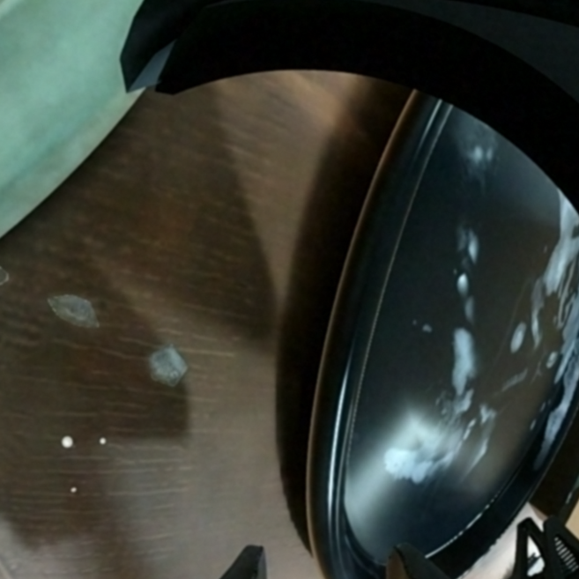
<question>Moving forward 77 mm along where it's aimed, does the hand stay short of point [308, 229]?</question>
<answer>No</answer>
<question>How far must you still advance to be level with point [327, 569]? Tell me briefly.</question>
<answer>That'd be 33 mm.</answer>
<question>Distance and direction, both horizontal and vertical, from the gripper's aim to point [434, 217]? Tell me briefly.</question>
<answer>Roughly 40 mm right and 77 mm up.</answer>
<question>What's the left-right and up-down distance between where the gripper is pointing and point [308, 229]? Tell me briefly.</question>
<answer>4 mm left and 73 mm up.</answer>
<question>Should the gripper go up or down in the onboard camera view so it's aimed squarely at point [327, 569]? Tell me briefly.</question>
<answer>Down, in its own frame.</answer>
